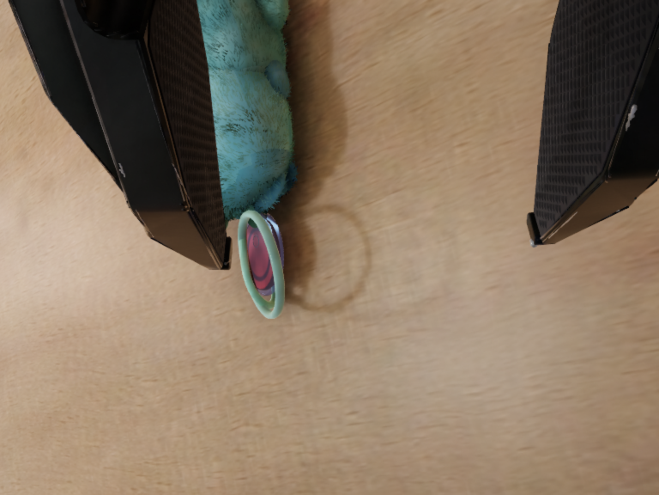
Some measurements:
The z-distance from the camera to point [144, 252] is 348 mm.
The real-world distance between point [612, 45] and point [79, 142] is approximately 341 mm.
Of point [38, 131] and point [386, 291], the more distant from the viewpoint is point [38, 131].
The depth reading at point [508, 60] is 228 mm.
